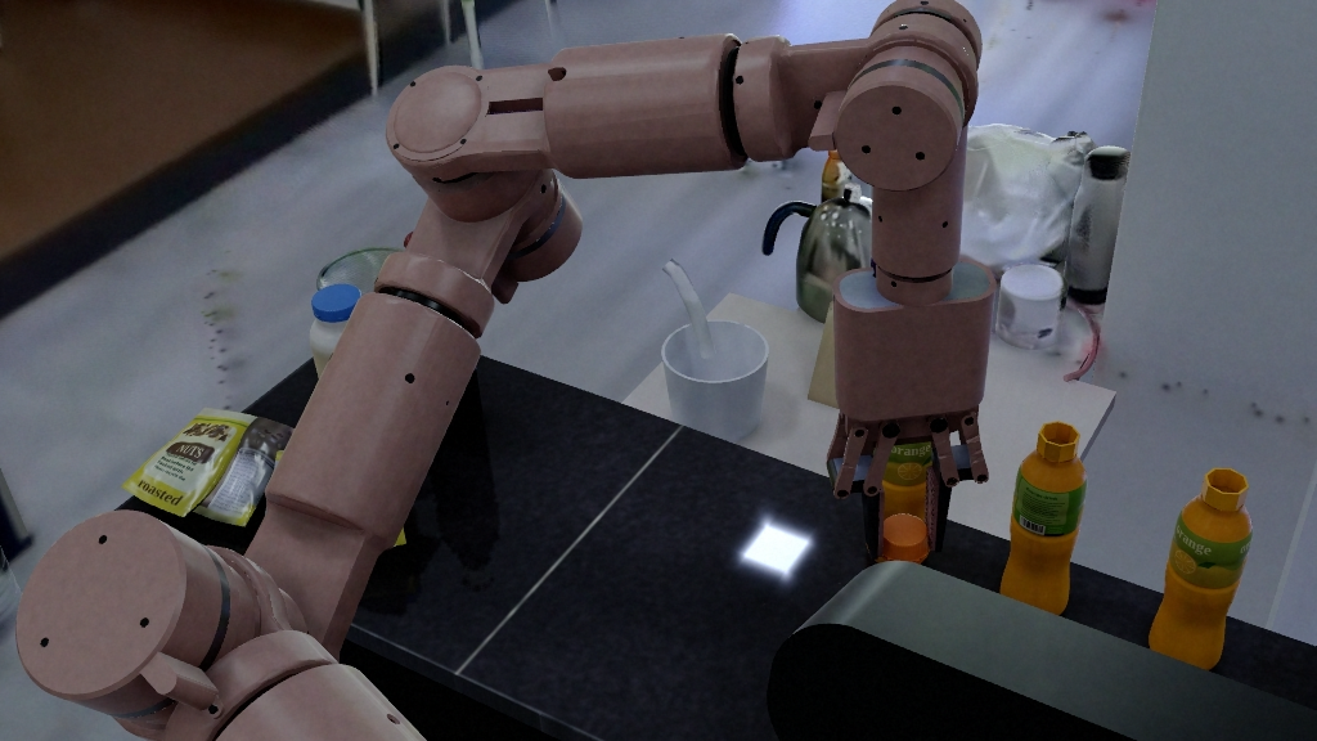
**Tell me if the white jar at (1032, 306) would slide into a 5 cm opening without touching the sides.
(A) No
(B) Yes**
A

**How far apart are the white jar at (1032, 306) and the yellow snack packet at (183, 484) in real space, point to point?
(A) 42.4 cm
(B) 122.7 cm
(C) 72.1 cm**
B

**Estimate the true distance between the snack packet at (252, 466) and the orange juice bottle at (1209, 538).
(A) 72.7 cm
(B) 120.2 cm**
A

